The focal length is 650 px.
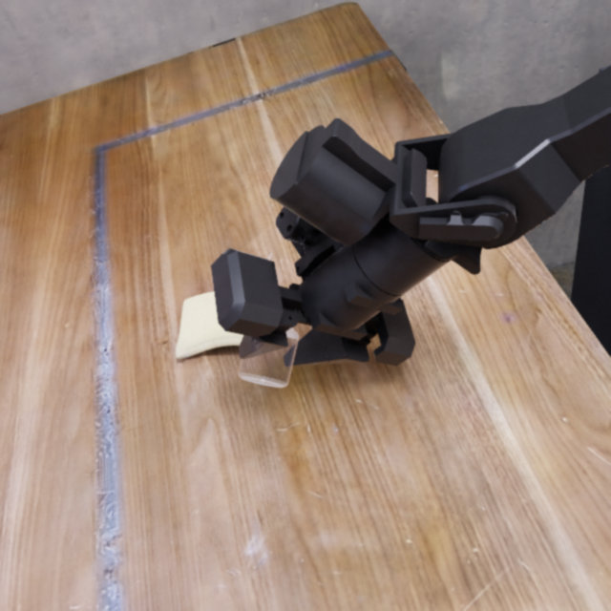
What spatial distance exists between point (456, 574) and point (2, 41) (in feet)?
3.630

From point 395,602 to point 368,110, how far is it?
26.11 inches

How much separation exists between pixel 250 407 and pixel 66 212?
46.8cm

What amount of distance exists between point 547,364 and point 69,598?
460 mm

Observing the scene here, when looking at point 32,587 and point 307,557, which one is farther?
point 32,587

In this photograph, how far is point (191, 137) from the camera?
97.3 cm

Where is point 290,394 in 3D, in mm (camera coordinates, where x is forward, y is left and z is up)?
(625, 14, -86)

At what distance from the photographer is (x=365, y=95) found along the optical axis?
3.096ft

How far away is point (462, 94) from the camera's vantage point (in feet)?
4.438

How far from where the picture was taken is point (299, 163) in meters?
0.408

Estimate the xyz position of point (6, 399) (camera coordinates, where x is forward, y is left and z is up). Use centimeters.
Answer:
(70.4, 32.6, -10.2)

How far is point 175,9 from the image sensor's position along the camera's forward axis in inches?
44.29

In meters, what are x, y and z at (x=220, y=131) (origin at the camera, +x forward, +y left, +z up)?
(0.968, 0.128, 0.261)

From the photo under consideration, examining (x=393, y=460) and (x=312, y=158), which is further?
(x=393, y=460)

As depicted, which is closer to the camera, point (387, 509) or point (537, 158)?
point (537, 158)

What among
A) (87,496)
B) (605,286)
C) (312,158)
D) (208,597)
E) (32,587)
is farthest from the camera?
(605,286)

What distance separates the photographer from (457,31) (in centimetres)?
125.1

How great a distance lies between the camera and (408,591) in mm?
484

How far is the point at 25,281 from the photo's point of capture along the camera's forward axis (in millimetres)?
833

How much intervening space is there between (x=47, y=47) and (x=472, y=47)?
79.9 cm

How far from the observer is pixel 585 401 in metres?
0.553

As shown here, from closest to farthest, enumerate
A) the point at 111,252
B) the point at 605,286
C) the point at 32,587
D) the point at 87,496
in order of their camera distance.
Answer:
the point at 32,587 → the point at 87,496 → the point at 111,252 → the point at 605,286

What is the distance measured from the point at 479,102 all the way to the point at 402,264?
1.066 m
